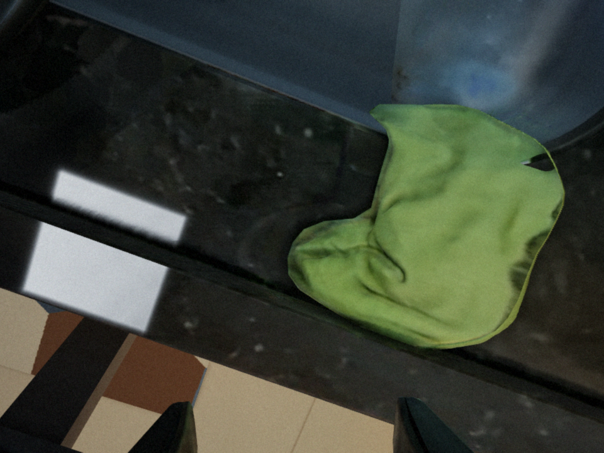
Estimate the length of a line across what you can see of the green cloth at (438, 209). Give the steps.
Actual span ≈ 13.5 cm
Edge pixels: (377, 332), (487, 113)
Apparent span = sqrt((487 - 377)^2 + (332 - 113)^2) = 245 px
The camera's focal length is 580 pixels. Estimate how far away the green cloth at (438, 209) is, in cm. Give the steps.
Distance = focal length * actual span / apparent span = 580 * 13.5 / 245 = 32.0 cm
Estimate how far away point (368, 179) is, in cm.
30.9
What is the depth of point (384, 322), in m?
0.324
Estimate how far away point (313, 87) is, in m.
0.410
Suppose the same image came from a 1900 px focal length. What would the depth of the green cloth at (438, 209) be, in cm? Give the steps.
Distance = focal length * actual span / apparent span = 1900 * 13.5 / 245 = 104.7 cm
